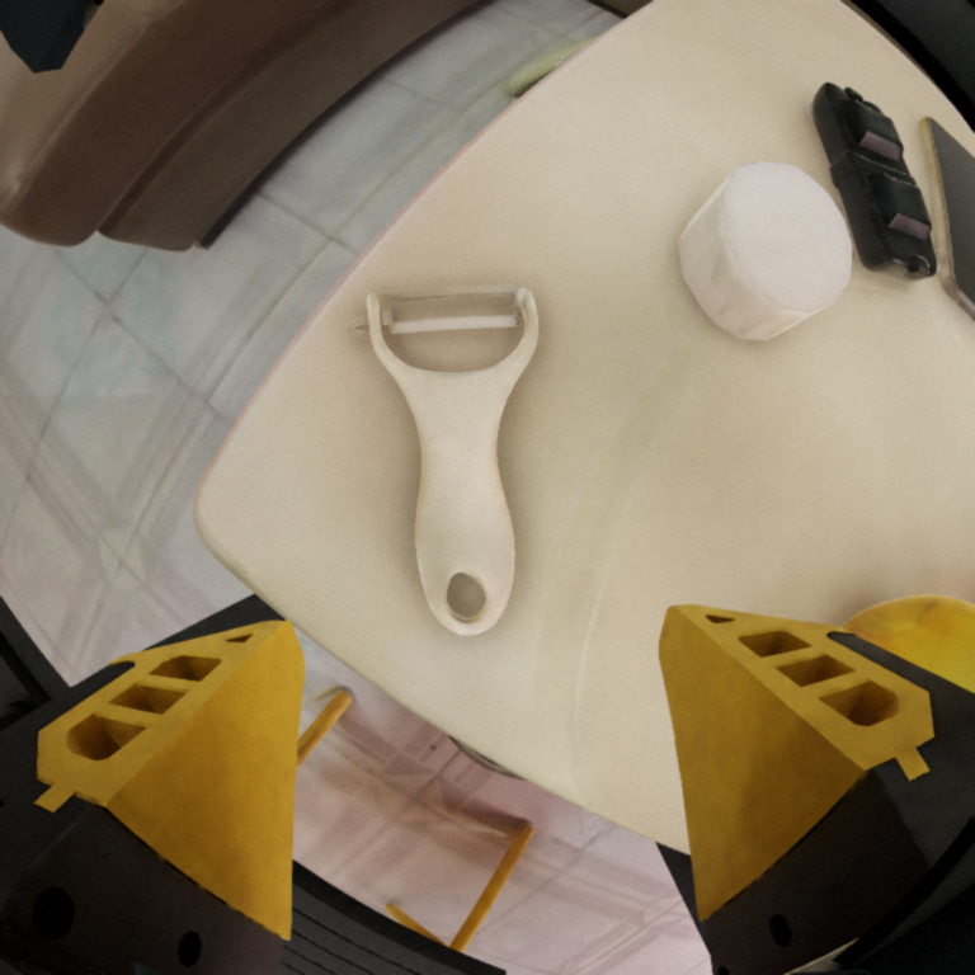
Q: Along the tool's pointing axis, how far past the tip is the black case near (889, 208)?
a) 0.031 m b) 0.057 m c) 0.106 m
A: c)
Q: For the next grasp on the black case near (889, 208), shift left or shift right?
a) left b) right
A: b)
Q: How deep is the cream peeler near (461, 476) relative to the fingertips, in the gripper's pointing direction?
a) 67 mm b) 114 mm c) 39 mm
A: a)
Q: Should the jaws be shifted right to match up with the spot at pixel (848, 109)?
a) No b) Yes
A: b)
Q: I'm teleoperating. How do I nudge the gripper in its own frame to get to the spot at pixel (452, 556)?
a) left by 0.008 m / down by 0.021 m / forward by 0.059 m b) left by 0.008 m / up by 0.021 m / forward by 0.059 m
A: a)
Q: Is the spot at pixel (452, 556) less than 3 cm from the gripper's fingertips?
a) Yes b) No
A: b)
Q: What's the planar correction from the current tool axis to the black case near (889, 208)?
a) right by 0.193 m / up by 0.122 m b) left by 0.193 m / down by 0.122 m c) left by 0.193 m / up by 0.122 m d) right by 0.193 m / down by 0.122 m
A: a)
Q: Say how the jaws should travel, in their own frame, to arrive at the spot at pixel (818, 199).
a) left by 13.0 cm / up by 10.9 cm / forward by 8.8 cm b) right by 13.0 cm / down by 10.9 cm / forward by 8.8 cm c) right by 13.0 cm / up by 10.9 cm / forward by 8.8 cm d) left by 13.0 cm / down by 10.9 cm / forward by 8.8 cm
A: c)
